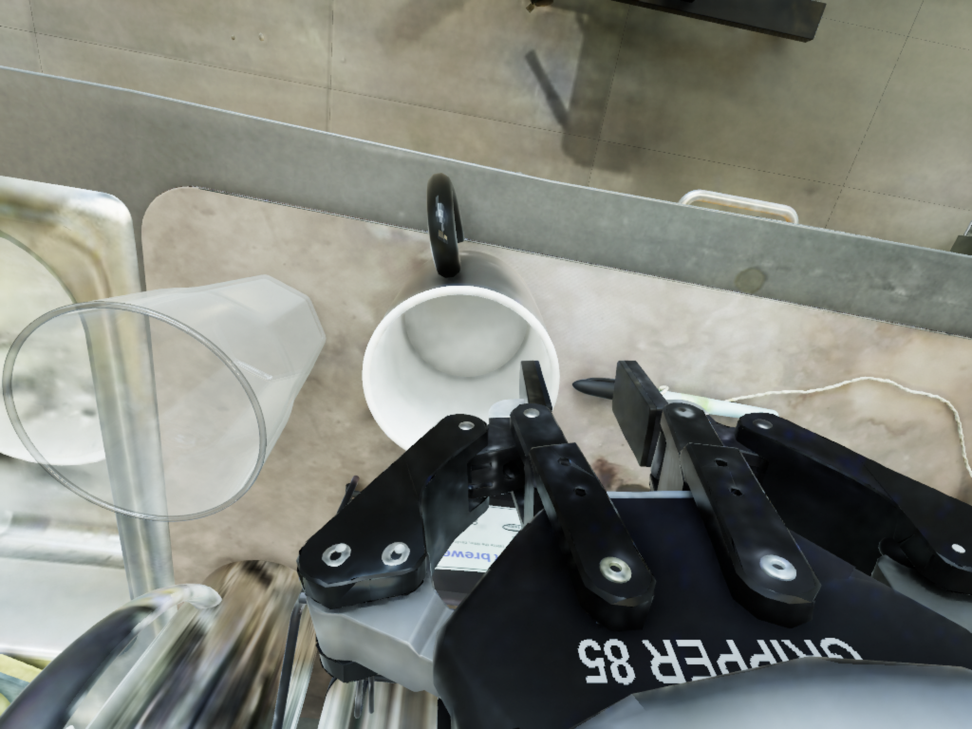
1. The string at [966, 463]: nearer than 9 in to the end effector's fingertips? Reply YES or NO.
NO
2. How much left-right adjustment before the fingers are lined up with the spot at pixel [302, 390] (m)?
The TCP must translate sideways to align with the spot at pixel [302, 390], by 0.155 m to the left.
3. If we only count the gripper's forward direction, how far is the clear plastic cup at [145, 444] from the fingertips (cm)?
The fingertips would draw even with the clear plastic cup at [145, 444] after a forward move of 2.4 cm.
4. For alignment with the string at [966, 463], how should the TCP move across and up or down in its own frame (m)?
The alignment correction needed for the string at [966, 463] in the gripper's frame is 0.312 m to the right and 0.118 m down.
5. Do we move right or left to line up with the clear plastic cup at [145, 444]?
In the photo, the clear plastic cup at [145, 444] is found to the left of the gripper.
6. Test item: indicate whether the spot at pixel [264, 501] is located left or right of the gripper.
Measured against the claw, the spot at pixel [264, 501] lies left.
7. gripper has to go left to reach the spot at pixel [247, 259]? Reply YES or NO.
YES
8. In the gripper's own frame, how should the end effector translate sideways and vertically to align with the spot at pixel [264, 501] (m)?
The in-plane displacement from the gripper axis to the spot at pixel [264, 501] amounts to 0.196 m to the left and 0.146 m down.
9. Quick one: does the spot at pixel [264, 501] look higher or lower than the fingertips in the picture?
The spot at pixel [264, 501] is lower in the picture.
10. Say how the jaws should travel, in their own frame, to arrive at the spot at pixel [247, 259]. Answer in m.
Measured from the fingertips in gripper coordinates, the spot at pixel [247, 259] lies 0.173 m to the left, 0.028 m up and 0.109 m forward.
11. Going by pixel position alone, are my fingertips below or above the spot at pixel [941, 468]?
The fingertips appear above the spot at pixel [941, 468] in the camera image.
